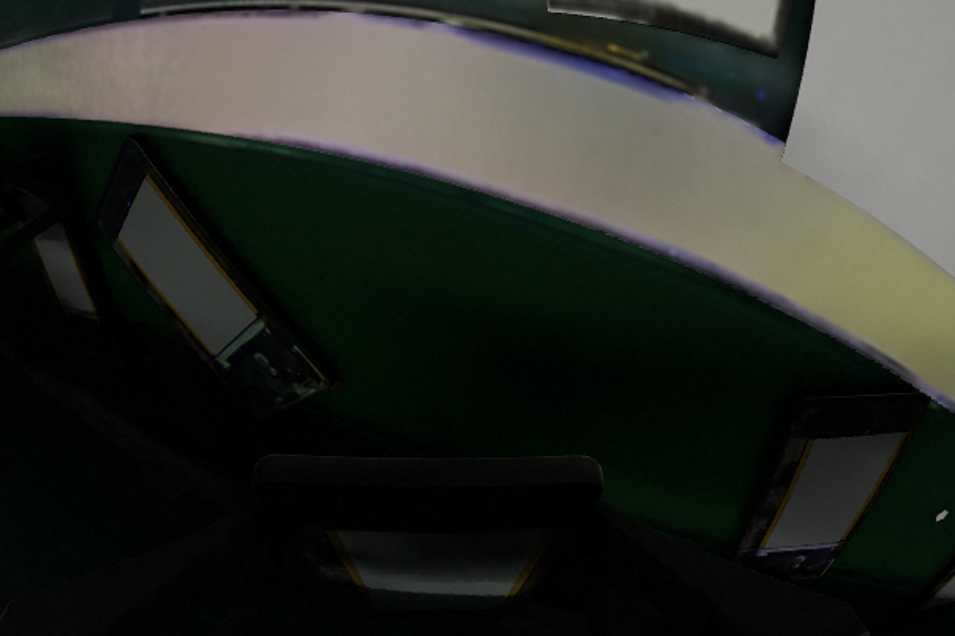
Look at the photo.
gripper move toward the white rail located at (289,93) ... left by 43 millimeters / up by 112 millimeters / forward by 54 millimeters
finger-to-black phone located at (93,338) gap ... 295 millimeters
